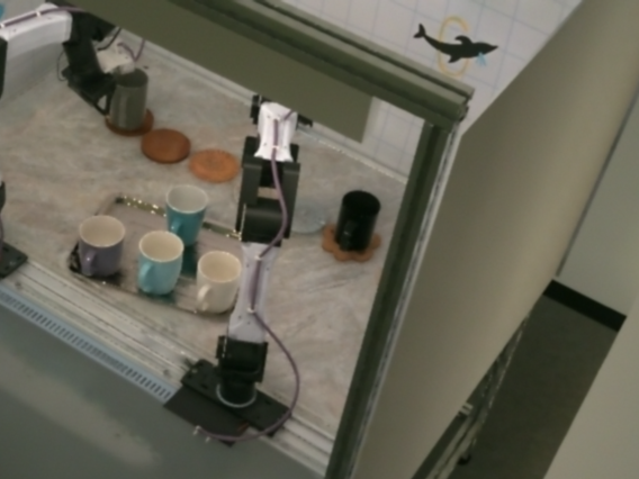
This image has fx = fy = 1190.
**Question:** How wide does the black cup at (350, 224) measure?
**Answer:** 8 centimetres

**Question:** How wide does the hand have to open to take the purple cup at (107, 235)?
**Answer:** 8 centimetres

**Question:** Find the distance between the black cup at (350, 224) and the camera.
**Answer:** 236 centimetres

